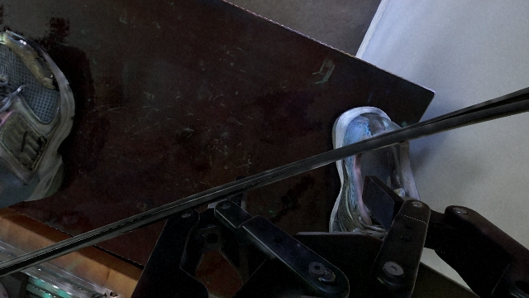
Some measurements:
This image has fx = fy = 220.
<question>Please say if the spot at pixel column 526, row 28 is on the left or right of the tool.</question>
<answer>Right.</answer>
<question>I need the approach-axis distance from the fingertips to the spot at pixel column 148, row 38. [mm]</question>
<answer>210 millimetres more.</answer>
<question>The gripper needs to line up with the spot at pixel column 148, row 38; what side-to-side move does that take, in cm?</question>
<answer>Close to 20 centimetres left.</answer>
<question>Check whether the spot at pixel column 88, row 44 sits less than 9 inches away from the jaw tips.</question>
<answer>no</answer>
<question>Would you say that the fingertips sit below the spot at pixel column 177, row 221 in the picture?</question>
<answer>No.</answer>
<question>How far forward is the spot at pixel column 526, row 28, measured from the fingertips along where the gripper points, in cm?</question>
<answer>15 centimetres in the pointing direction.</answer>
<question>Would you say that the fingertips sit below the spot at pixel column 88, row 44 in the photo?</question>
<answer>Yes.</answer>
